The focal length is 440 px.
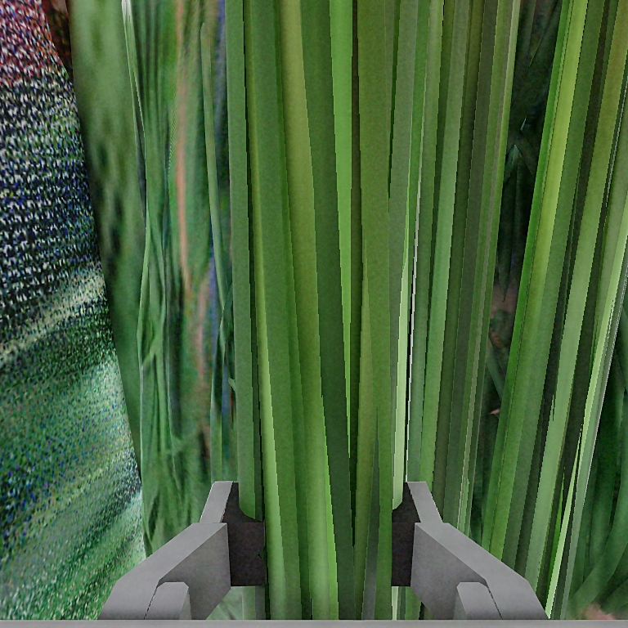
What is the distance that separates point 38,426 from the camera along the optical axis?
23.7cm

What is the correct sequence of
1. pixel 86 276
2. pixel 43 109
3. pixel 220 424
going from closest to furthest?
pixel 220 424 < pixel 43 109 < pixel 86 276

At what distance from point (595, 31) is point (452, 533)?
15.4 centimetres

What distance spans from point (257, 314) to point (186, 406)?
159 mm

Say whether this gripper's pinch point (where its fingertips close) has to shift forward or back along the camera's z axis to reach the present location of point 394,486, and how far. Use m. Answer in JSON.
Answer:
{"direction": "back", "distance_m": 0.018}

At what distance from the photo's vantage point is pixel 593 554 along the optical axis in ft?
0.817

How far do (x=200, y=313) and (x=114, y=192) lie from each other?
12.8 cm

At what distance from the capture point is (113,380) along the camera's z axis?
12.10 inches

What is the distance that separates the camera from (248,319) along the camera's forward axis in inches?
3.47

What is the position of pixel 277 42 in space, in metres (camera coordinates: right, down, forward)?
(-0.006, -0.044, 0.073)

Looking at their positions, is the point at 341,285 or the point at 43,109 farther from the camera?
the point at 43,109

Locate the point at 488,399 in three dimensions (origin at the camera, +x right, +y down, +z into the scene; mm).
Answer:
(87, 42, 220)

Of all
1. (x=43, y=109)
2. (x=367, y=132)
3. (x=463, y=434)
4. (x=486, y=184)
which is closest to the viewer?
(x=367, y=132)

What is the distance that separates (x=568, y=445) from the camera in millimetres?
181

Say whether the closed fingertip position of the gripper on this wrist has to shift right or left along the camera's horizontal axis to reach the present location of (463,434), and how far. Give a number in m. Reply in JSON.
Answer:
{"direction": "right", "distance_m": 0.060}

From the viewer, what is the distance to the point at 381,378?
87mm

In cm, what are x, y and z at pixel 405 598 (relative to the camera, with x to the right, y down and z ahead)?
(4.4, 13.6, 21.1)

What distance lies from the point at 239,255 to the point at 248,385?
0.088 feet

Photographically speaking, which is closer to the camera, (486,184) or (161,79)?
(486,184)

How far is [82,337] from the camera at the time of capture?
10.81 inches

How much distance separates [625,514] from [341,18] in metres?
0.262

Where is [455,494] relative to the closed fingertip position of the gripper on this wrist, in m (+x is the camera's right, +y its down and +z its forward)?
(0.059, 0.028, 0.072)

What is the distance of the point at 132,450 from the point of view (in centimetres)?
33.2

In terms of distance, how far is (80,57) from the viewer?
0.261 meters

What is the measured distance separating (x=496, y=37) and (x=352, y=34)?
0.097m

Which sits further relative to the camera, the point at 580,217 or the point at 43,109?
the point at 43,109

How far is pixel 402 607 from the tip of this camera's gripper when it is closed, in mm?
138
